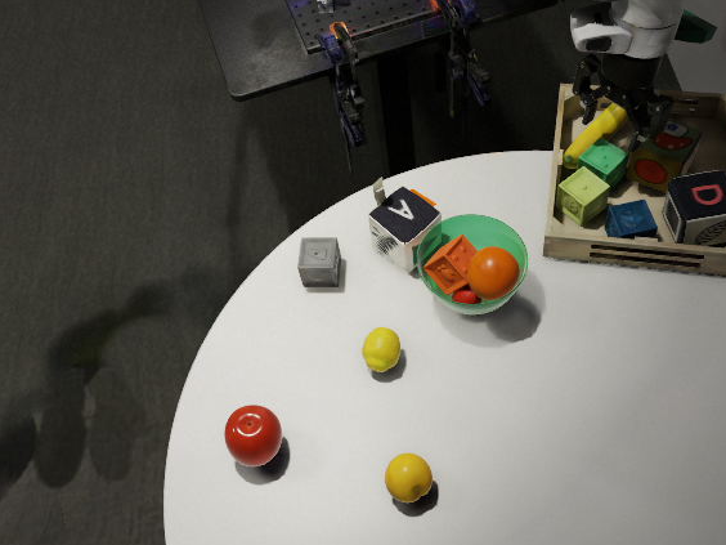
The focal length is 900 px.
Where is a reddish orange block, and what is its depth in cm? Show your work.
Location: (457, 263)
Edges: (435, 282), (474, 247)
Size in pixels = √((474 - 435)² + (282 - 247)²) = 52 px
Actual size ≈ 7.4 cm
Depth = focal length · actual size / size in pixels = 900 · 7.4 / 52 = 128.1 cm
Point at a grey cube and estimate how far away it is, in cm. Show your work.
Location: (321, 260)
Edges: (319, 237), (319, 287)
Size in pixels = 287 - 237 = 50 px
Actual size ≈ 7.6 cm
Depth = focal length · actual size / size in pixels = 900 · 7.6 / 50 = 136.8 cm
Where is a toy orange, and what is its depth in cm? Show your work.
Location: (485, 277)
Edges: (473, 292), (510, 255)
Size in pixels = √((510 - 473)² + (292 - 255)²) = 52 px
Actual size ≈ 7.0 cm
Depth = focal length · actual size / size in pixels = 900 · 7.0 / 52 = 121.2 cm
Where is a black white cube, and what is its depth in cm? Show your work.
Location: (407, 228)
Edges: (381, 251), (414, 190)
Size in pixels = √((414 - 381)² + (251 - 190)²) = 69 px
Actual size ≈ 10.5 cm
Depth = focal length · actual size / size in pixels = 900 · 10.5 / 69 = 137.0 cm
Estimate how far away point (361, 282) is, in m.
1.34
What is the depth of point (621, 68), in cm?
118.2
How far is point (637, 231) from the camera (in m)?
1.27
